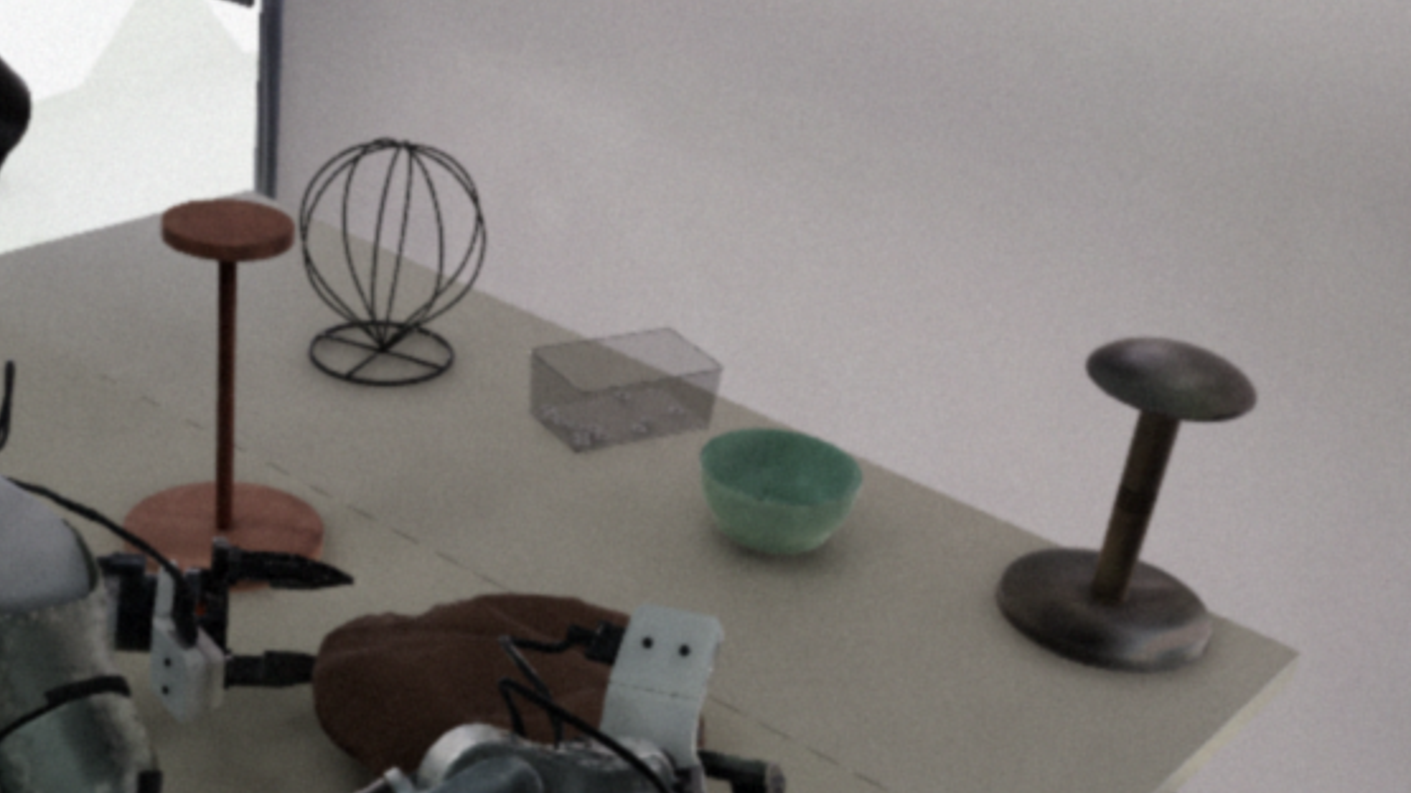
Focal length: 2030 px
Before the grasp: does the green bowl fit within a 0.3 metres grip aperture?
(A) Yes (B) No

A

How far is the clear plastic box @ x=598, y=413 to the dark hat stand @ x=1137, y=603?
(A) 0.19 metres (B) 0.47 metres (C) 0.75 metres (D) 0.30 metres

B

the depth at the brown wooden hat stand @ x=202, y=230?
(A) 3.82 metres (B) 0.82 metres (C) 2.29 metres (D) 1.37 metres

D

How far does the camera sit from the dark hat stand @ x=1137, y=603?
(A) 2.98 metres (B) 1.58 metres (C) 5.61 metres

B

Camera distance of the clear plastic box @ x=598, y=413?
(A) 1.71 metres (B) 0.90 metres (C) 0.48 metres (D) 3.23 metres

A

